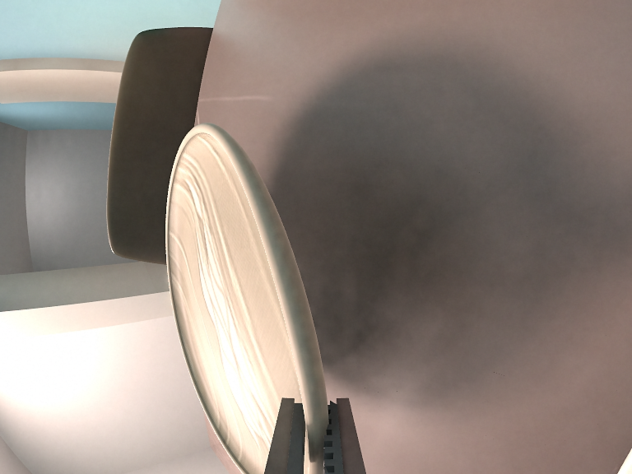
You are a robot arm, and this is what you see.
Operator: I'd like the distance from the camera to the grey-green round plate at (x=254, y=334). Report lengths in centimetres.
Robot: 10.0 centimetres
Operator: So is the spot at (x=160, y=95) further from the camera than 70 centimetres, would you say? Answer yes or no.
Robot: No
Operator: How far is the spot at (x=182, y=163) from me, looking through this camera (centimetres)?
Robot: 15.1 centimetres
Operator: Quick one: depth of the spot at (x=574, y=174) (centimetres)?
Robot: 7.0 centimetres
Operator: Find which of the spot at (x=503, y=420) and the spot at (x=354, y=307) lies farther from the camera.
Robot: The spot at (x=354, y=307)
